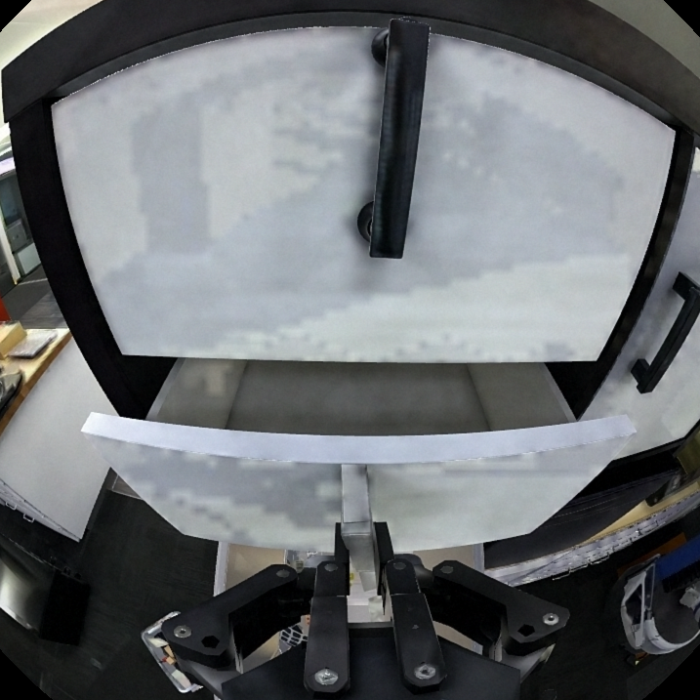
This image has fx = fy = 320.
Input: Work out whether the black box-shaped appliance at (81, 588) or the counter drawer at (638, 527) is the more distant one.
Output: The black box-shaped appliance
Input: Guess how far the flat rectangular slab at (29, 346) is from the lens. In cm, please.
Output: About 101.3 cm
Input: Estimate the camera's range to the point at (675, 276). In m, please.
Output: About 0.132 m
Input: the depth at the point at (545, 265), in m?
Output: About 0.139 m
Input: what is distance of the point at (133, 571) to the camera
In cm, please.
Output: About 105.9 cm
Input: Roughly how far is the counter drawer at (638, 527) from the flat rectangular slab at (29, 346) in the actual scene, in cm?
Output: About 255.3 cm
